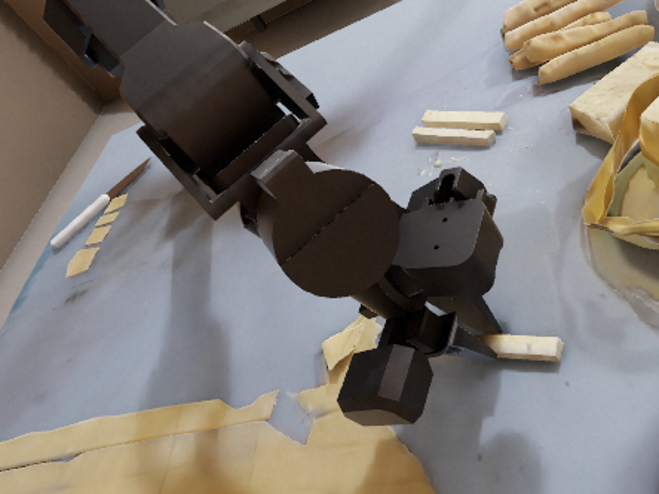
The estimated distance from the surface at (371, 445) to the rolled dough stick near (561, 15) is 47.5 centimeters.
Relative to the camera, the yellow dough strip near (3, 451) sits at a depth of 64.9 centimeters.
Of the rolled dough stick near (561, 15) and the surface at (441, 201), the one sitting further away is the rolled dough stick near (561, 15).
The real-world distance between the surface at (319, 187) and the yellow plastic bag near (625, 205) is approximately 29.9 centimeters.
